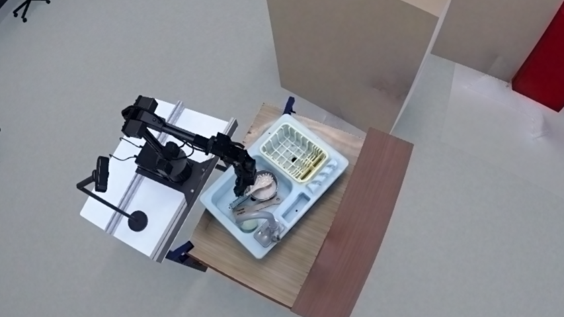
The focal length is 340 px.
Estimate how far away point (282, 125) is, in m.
1.06
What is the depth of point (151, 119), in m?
0.78
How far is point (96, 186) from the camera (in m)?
0.76
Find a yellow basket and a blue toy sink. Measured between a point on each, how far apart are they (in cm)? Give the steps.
Yellow basket: at (305, 175), depth ≈ 101.8 cm
Blue toy sink: at (252, 239), depth ≈ 93.6 cm
Gap across the image ≈ 24.1 cm
Depth gap = 101.8 - 93.6 = 8.2 cm
Distance = sqrt(gap across the image^2 + depth gap^2) = sqrt(24.1^2 + 8.2^2) = 25.5 cm
